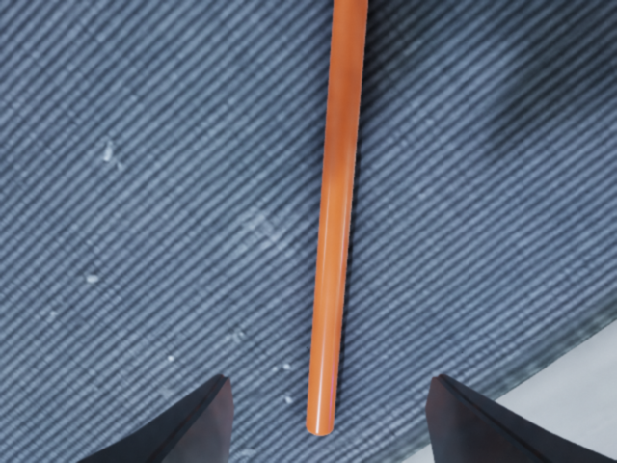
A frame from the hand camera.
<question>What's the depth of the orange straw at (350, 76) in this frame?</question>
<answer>13.9 centimeters</answer>
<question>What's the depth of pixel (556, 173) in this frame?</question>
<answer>15.3 centimeters</answer>
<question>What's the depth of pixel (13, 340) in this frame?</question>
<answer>17.0 centimeters</answer>
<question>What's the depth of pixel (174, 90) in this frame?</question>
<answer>14.8 centimeters</answer>
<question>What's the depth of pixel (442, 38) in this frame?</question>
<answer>14.4 centimeters</answer>
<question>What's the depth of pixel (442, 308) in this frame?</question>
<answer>16.4 centimeters</answer>
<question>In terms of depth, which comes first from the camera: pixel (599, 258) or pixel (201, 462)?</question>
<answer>Pixel (201, 462)</answer>
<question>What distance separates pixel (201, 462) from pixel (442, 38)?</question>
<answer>11.5 centimeters</answer>
